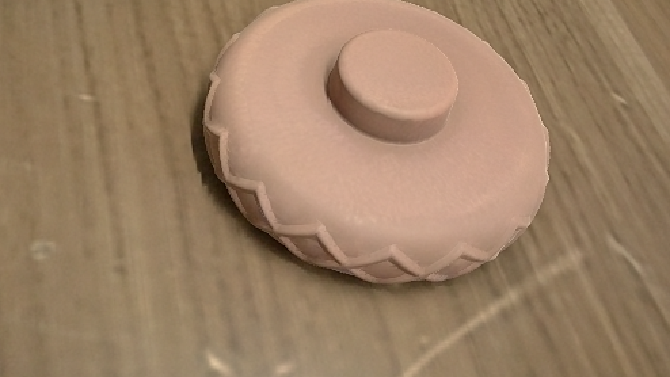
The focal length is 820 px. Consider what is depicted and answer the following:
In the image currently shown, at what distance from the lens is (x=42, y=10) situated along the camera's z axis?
19.2cm

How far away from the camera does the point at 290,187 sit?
0.514ft

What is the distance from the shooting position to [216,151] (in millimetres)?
166

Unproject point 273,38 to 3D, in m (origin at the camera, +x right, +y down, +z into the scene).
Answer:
(-0.014, -0.033, 0.179)

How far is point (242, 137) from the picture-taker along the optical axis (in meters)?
0.162

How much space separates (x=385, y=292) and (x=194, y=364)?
0.136ft

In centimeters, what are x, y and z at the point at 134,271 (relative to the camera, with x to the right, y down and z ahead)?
(-3.9, 1.6, 15.7)

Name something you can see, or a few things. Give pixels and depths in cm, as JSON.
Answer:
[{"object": "pink disk", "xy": [392, 185], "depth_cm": 16.1}]

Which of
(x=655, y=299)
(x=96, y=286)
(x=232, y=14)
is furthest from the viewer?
(x=232, y=14)

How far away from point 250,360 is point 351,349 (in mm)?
20

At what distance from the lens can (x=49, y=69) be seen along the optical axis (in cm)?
18.2

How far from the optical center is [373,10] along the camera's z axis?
7.56 inches

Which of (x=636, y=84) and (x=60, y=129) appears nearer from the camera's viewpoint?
(x=60, y=129)

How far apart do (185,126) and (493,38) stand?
90mm

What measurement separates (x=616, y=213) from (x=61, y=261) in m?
0.124

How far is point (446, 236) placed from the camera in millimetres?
159

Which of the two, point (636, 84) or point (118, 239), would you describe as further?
point (636, 84)

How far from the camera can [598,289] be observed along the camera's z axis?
0.589ft
